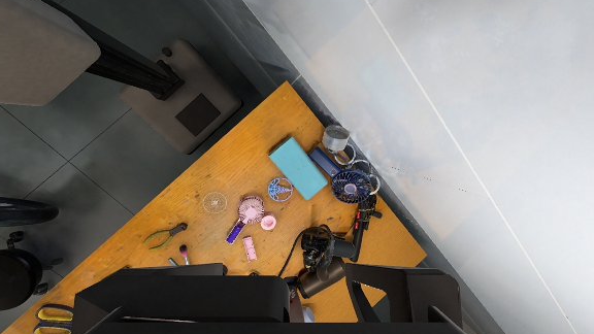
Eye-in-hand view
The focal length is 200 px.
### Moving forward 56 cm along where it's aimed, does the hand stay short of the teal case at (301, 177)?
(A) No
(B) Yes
A

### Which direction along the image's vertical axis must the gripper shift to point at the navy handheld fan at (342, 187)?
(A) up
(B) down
A

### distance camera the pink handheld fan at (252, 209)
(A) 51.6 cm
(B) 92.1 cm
A

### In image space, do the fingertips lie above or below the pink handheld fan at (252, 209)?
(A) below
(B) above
A

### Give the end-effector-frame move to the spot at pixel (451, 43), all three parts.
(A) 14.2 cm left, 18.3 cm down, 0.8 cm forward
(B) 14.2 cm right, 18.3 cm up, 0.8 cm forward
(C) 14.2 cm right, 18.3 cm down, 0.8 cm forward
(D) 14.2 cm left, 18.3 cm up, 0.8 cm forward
B

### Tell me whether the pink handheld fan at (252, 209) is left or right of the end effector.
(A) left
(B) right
A

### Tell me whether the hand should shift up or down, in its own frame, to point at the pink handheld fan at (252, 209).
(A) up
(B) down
B

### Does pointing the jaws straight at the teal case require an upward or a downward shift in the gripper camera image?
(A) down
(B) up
B

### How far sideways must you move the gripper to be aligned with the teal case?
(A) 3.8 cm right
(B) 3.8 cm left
A

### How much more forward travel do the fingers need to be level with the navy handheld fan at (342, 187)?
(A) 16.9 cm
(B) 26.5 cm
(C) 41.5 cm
C

